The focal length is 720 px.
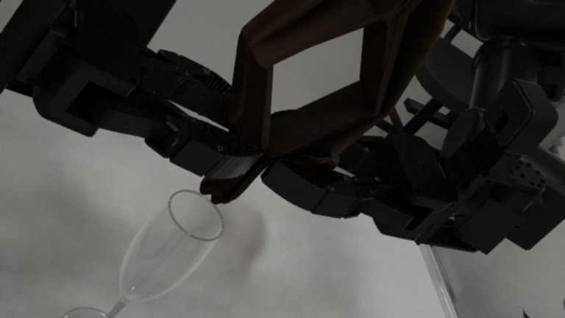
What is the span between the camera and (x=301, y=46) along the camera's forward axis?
18.96 inches

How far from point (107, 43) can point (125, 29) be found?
30 millimetres

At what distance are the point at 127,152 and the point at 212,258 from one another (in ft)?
0.597

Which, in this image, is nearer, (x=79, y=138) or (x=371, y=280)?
(x=79, y=138)

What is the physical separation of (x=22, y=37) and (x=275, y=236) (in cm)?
62.6

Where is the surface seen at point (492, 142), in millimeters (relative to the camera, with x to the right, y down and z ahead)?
(180, -14, 620)

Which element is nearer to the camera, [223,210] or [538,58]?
[538,58]

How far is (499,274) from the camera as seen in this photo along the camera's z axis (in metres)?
1.204

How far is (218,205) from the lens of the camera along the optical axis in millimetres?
993

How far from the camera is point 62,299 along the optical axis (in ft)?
2.444

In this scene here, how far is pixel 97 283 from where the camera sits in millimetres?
785

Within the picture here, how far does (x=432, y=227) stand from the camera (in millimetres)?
662

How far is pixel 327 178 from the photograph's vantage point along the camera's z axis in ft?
1.869

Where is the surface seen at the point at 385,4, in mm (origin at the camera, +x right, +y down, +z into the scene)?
(66, -98, 463)

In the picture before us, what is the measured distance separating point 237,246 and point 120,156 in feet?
0.635

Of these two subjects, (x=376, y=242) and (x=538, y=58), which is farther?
(x=376, y=242)

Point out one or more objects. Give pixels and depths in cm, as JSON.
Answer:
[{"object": "clear wine glass", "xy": [140, 274], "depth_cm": 63.1}]

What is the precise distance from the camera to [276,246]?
3.301ft
